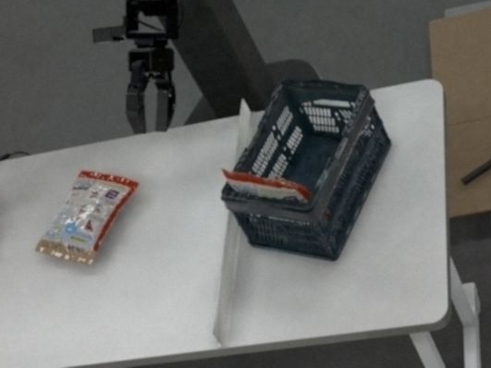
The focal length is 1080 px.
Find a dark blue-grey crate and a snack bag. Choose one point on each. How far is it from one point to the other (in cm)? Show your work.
Dark blue-grey crate: pixel (354, 168), depth ≈ 207.1 cm
Snack bag: pixel (261, 187), depth ≈ 196.9 cm
Offset in the image plane ≈ 17.9 cm
Depth offset = 207.1 − 196.9 = 10.2 cm
Straight-line distance = √(offset in the image plane² + depth offset²) = √(17.9² + 10.2²) = 20.6 cm
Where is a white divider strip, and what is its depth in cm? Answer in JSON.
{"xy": [224, 296], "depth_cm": 203.5}
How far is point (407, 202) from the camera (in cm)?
206.9
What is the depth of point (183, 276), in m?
2.138
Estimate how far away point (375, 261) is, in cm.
199.7
